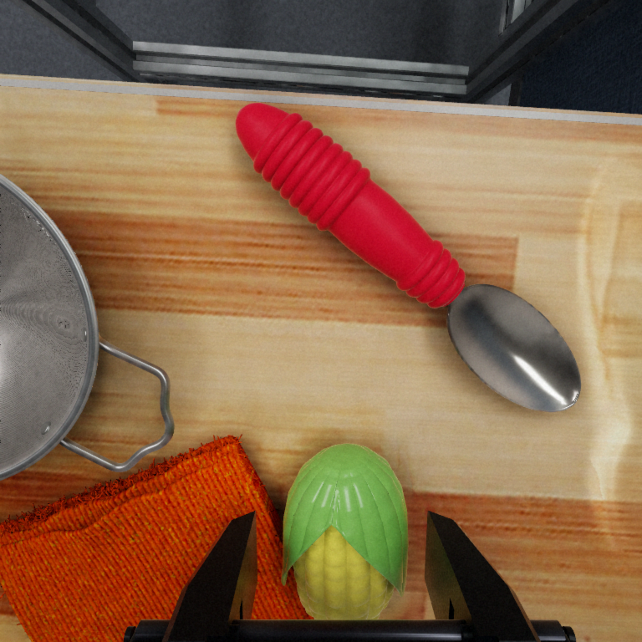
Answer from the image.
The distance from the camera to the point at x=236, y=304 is 6.4 in.
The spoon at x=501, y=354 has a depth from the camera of 6.4 in.
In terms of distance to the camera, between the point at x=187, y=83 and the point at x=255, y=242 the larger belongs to the point at x=187, y=83.
